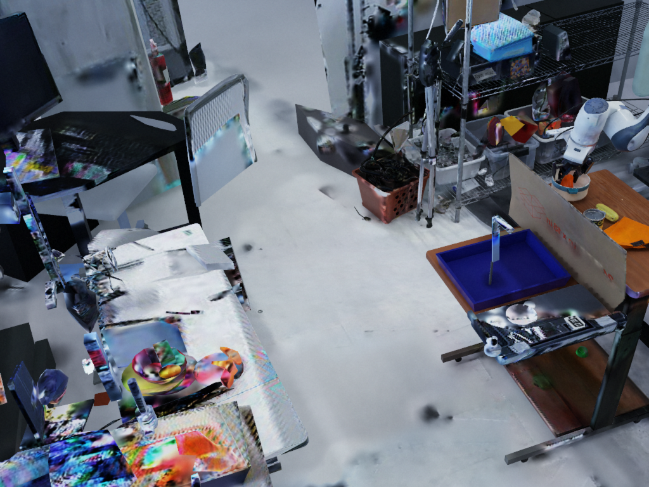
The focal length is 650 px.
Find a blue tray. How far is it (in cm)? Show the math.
Location: (522, 252)
Edges: (453, 283), (552, 255)
Apparent size = √((552 - 453)² + (283 - 255)²) = 103 px
Real size ≈ 35.5 cm
Distance from the camera = focal length · real size / apparent size = 650 · 35.5 / 103 = 224.0 cm
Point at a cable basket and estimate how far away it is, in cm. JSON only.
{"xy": [392, 191], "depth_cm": 335.1}
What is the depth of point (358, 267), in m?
3.252
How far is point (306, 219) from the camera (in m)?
3.615
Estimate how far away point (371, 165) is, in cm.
346.0
